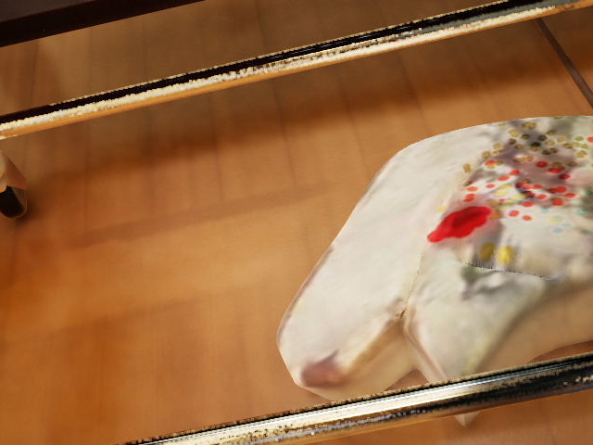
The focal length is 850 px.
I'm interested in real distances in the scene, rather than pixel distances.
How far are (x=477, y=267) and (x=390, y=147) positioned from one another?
23.6 cm

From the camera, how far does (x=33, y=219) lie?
0.701m

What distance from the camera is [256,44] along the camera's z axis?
0.803m

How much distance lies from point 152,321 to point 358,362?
19.1 centimetres

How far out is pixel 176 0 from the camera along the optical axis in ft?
1.562

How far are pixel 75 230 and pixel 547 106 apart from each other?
38.5cm

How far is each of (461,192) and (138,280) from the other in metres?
0.253

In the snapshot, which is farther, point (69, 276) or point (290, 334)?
point (69, 276)

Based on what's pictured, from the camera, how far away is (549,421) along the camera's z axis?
0.488m

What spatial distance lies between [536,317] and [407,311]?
0.068 meters

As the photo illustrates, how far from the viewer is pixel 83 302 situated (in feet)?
2.056

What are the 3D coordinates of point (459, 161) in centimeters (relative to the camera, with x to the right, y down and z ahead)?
(10.6, -3.9, 55.1)

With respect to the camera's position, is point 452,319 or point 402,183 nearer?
point 452,319

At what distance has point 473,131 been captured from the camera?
0.572 m

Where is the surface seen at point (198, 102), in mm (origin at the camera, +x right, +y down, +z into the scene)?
(-87, -107, 761)

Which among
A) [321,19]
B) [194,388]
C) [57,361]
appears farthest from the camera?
[321,19]

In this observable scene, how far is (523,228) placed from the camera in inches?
17.96

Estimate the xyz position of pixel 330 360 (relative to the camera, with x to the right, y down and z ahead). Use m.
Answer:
(0.019, 0.076, 0.473)

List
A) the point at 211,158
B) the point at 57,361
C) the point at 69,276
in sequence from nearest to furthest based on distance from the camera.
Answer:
the point at 57,361
the point at 69,276
the point at 211,158

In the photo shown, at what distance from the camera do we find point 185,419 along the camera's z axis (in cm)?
54.1

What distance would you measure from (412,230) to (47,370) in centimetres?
27.2

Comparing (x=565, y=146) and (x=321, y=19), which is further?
(x=321, y=19)

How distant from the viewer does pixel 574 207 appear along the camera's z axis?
0.466 meters
